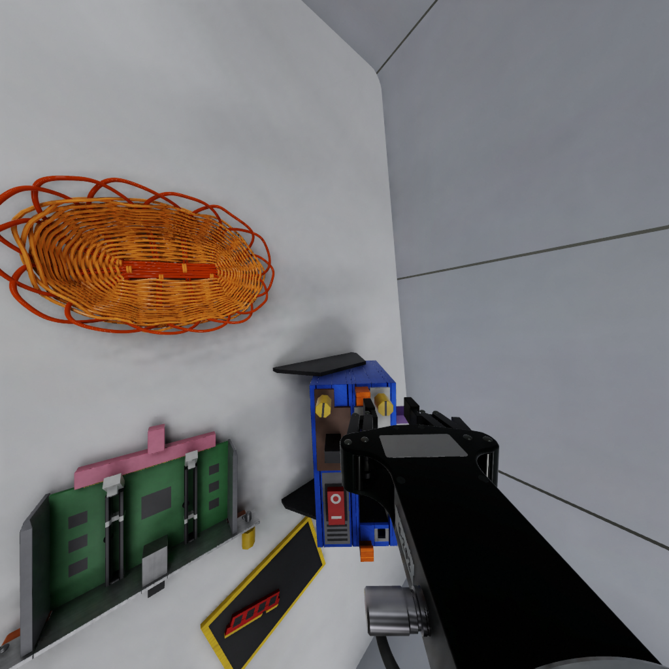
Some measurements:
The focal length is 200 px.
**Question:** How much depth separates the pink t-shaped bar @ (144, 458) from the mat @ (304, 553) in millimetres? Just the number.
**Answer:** 129

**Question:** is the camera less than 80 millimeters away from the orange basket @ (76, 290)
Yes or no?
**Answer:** no

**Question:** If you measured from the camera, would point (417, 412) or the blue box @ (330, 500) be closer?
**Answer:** point (417, 412)

